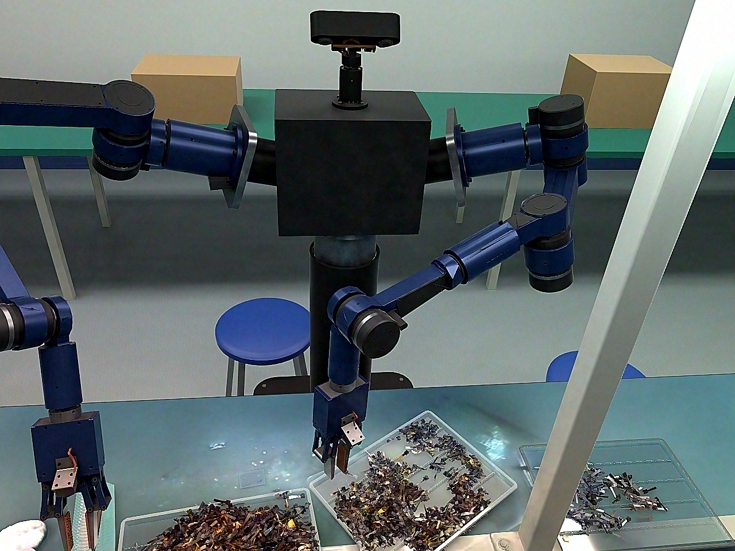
Which would the camera see as farther away: point [94, 108] or point [302, 205]? Point [302, 205]
Give me the depth of point [316, 302]. Around 4.4 ft
Is it the case that point [81, 151] is closer to the camera than the light grey post at [660, 182]? (Y/N) N
